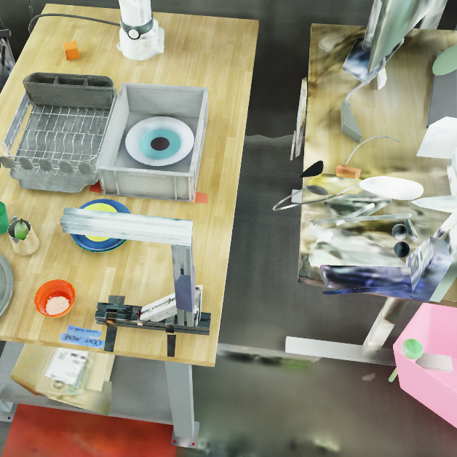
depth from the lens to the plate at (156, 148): 6 ft
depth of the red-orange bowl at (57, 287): 5 ft
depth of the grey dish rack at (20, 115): 6 ft
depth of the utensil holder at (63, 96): 6 ft
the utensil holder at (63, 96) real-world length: 1 ft
